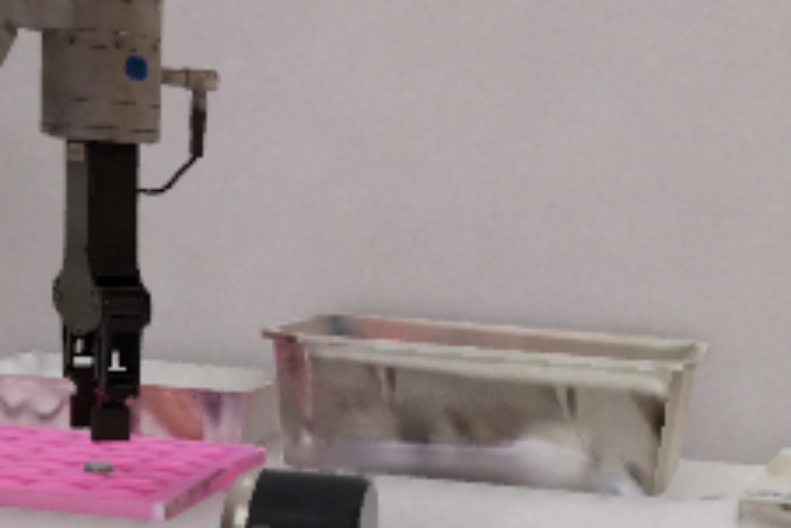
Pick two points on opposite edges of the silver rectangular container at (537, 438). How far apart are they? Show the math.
Physical span ≈ 23.4 cm
Opposite edges: (277, 388), (685, 420)
Span in the image = √((685 - 277)² + (420 - 388)²) = 409 px
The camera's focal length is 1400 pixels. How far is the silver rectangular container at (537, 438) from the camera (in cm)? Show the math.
Distance = focal length · physical span / span in the image = 1400 · 23.4 / 409 = 80.1 cm
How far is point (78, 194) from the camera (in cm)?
70.0
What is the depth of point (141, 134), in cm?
69.2
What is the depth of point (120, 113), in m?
0.68
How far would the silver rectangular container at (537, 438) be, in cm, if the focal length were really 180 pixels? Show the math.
Distance = focal length · physical span / span in the image = 180 · 23.4 / 409 = 10.3 cm
